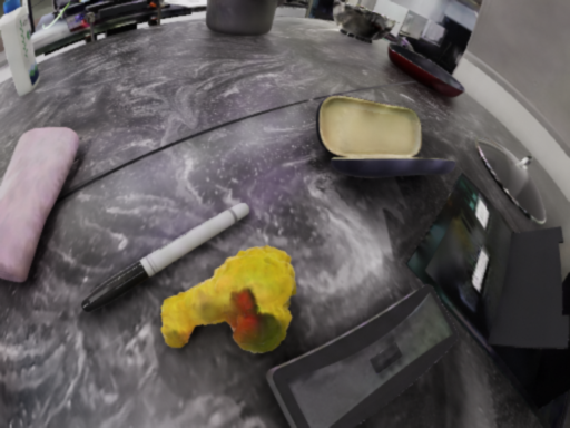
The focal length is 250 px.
Could you figure out which of the whiteboard eraser seen at column 355, row 363 and the glasses case seen at column 393, row 146 is farther away? Use a full sentence.

In this photo, of the whiteboard eraser seen at column 355, row 363 and the glasses case seen at column 393, row 146, the more distant one is the glasses case.

How far from the camera would you say the pink cloth seen at column 30, row 164 is? (in m) No need to be exact. Use a full sentence.

Relative to the camera, the pink cloth seen at column 30, row 164 sits at a depth of 0.13 m.

Can you tell how far the point at column 157, row 357 is from the camera? (in m) No need to be exact. Use a full sentence.

Looking through the camera, the point at column 157, row 357 is about 0.12 m away.

Give the depth of the glass lid seen at column 505, row 175 relative to the camera. (in m) No need to be exact. Use a full sentence.

The camera depth at the glass lid seen at column 505, row 175 is 0.33 m.

